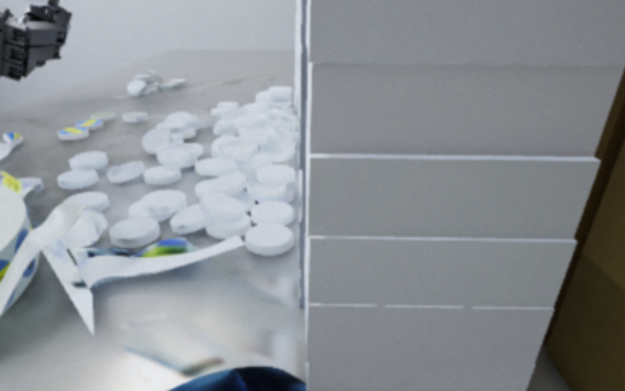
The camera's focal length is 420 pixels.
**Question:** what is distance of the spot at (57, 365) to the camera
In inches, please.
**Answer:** Around 11.3 in.

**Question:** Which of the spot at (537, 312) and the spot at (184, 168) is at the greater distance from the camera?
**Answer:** The spot at (184, 168).

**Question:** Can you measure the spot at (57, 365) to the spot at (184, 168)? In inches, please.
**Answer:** Around 15.6 in.

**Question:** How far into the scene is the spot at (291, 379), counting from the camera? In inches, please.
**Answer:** Around 11.0 in.

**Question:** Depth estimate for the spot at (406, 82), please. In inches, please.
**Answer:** Around 7.4 in.

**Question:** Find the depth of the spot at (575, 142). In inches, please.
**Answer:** Around 8.0 in.

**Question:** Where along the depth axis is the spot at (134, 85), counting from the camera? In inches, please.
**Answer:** Around 44.5 in.

